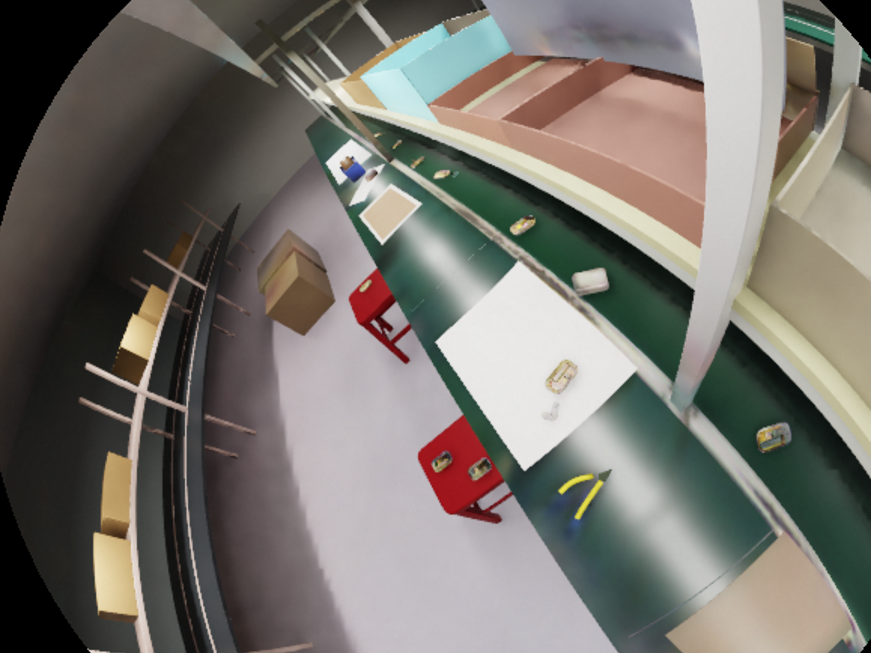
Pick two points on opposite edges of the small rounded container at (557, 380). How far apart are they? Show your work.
True size ≈ 8.7 cm
Edges: (550, 391), (572, 362)
Size in the image = √((572 - 550)² + (391 - 362)²) = 36 px
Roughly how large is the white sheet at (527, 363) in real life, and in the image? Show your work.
True size ≈ 34.7 cm
Edges: (481, 408), (579, 314)
Size in the image = √((579 - 481)² + (408 - 314)²) = 136 px
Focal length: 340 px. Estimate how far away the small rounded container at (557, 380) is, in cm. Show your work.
Distance = focal length × true size / size in the image = 340 × 8.7 / 36 = 82.2 cm
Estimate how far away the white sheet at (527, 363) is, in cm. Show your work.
Distance = focal length × true size / size in the image = 340 × 34.7 / 136 = 86.8 cm
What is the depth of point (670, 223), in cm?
32.1
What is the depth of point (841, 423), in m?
0.18
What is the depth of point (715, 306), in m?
0.27
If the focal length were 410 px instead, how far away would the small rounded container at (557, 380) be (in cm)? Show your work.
Distance = focal length × true size / size in the image = 410 × 8.7 / 36 = 99.1 cm
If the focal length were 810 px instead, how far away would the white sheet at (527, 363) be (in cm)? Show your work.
Distance = focal length × true size / size in the image = 810 × 34.7 / 136 = 206.7 cm
